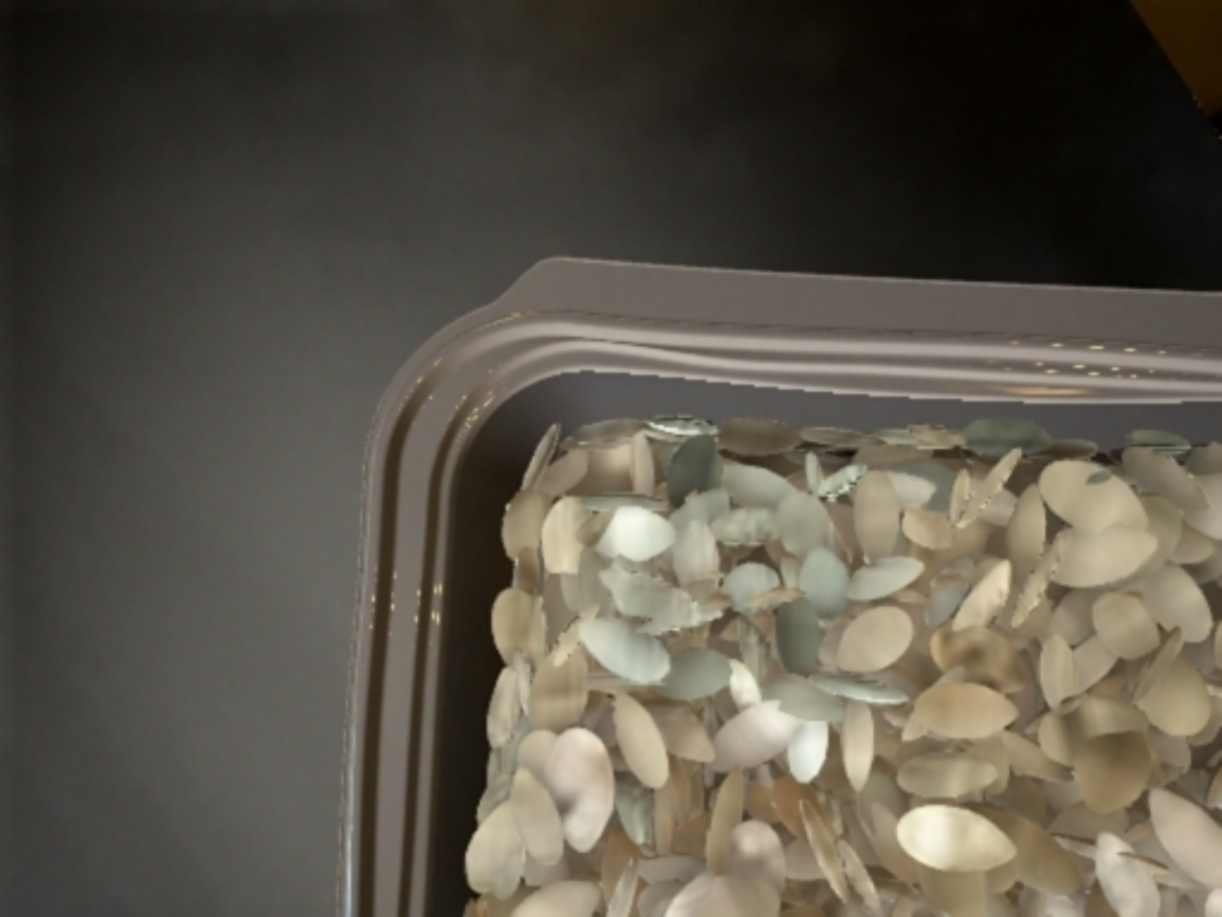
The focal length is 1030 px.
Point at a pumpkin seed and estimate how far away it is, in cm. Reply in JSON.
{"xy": [1001, 674], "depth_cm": 17.7}
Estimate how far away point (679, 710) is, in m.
0.191
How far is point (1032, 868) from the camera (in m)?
0.168
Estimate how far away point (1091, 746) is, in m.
0.172
